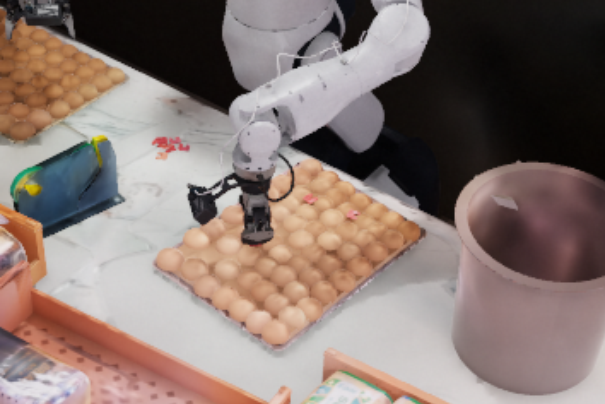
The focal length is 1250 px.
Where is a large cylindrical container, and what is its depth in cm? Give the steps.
Pixel: (523, 290)
Edge pixels: (545, 395), (553, 164)
Apparent span = √((553 − 545)² + (395 − 164)²) = 231 px
True span ≈ 40.7 cm
Depth = focal length × true span / apparent span = 1250 × 40.7 / 231 = 220.2 cm
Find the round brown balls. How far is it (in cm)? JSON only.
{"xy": [323, 262], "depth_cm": 234.3}
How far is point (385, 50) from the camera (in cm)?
222.1
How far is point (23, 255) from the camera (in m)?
2.18
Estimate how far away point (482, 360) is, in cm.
217.4
